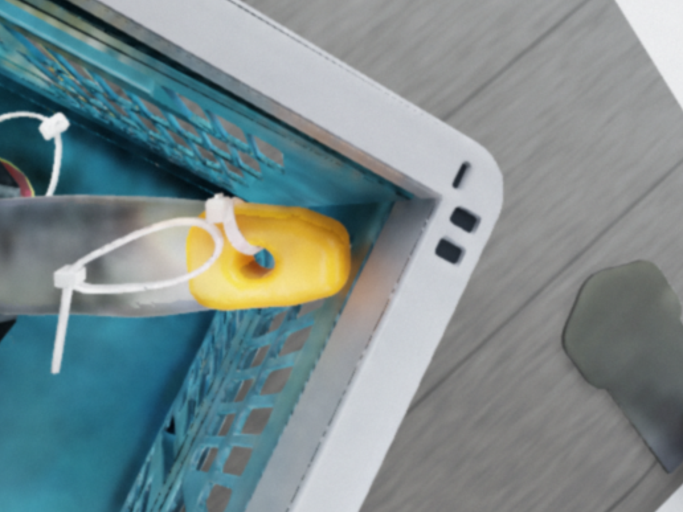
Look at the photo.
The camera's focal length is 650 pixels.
farther one between pixel (645, 360) and pixel (436, 189) = pixel (645, 360)
range to pixel (675, 319) = 29.2 centimetres
pixel (466, 97) z distance from camera = 26.1 centimetres
depth at pixel (463, 312) = 26.6 centimetres
pixel (569, 307) camera depth = 28.0 centimetres
pixel (438, 90) depth (from camera) = 25.8 centimetres
